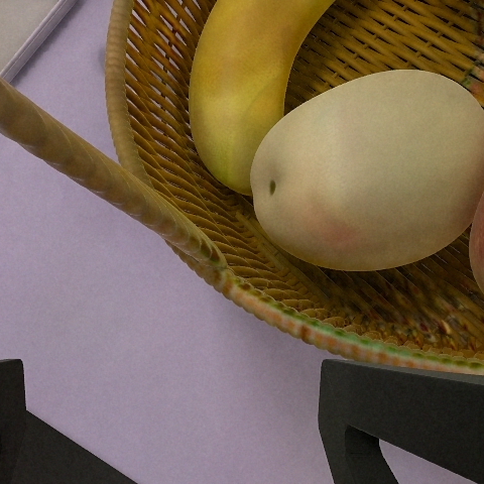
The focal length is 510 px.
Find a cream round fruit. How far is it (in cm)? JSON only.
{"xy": [403, 172], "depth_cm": 15.1}
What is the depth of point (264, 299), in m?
0.14
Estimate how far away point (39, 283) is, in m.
0.28
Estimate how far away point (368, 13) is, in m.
0.25
